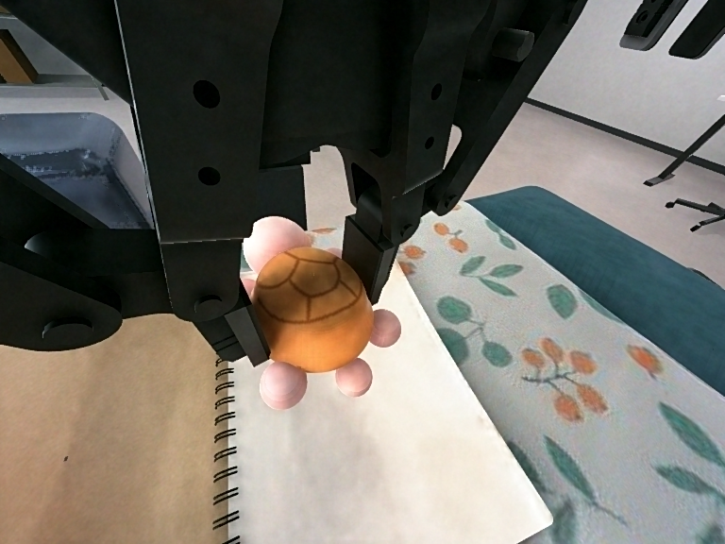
<question>What's the camera depth reading for the small orange toy turtle seen at column 334, row 319?</question>
<answer>78 mm.</answer>
<question>What's the camera depth reading for the spot at pixel column 396, row 204?</question>
<answer>65 mm.</answer>
<question>What's the camera depth reading for the spot at pixel column 334, row 346?</question>
<answer>80 mm.</answer>
<question>What's the camera depth reading for the spot at pixel column 439, row 79?</question>
<answer>41 mm.</answer>
